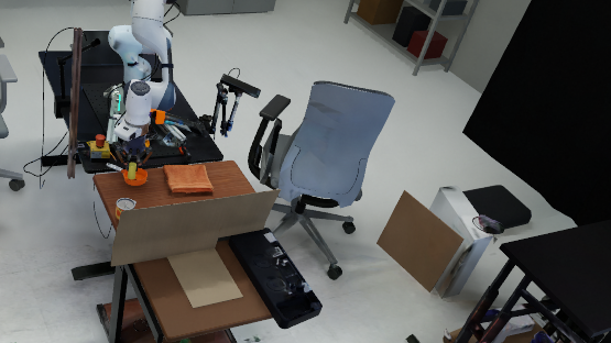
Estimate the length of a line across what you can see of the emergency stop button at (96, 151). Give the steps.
Physical size ≈ 10.9 cm
Opposite edges: (96, 135), (96, 162)
Size in pixels = 162 - 135 = 27 px
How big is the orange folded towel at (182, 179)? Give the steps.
Physical size ≈ 16.7 cm
Opposite edges: (166, 179), (207, 179)
Size in pixels = 207 - 166 = 41 px
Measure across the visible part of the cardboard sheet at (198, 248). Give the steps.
Physical size ≈ 36.5 cm
Opposite edges: (192, 201), (206, 305)
Size in pixels = √((206 - 192)² + (305 - 201)²) = 105 px
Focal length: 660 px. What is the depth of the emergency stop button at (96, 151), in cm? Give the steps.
Depth = focal length · physical size / size in pixels = 660 · 10.9 / 27 = 266.4 cm
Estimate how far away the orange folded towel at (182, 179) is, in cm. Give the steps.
Depth = focal length · physical size / size in pixels = 660 · 16.7 / 41 = 268.8 cm
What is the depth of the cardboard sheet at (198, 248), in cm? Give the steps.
Depth = focal length · physical size / size in pixels = 660 · 36.5 / 105 = 229.4 cm
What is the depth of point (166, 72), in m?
2.34
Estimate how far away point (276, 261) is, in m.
2.44
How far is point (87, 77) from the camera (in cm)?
312.5
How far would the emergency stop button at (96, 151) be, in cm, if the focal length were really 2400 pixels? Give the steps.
Depth = focal length · physical size / size in pixels = 2400 · 10.9 / 27 = 968.9 cm
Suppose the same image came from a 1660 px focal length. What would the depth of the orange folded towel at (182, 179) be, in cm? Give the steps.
Depth = focal length · physical size / size in pixels = 1660 · 16.7 / 41 = 676.1 cm
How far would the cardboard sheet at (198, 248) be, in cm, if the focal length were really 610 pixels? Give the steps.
Depth = focal length · physical size / size in pixels = 610 · 36.5 / 105 = 212.0 cm
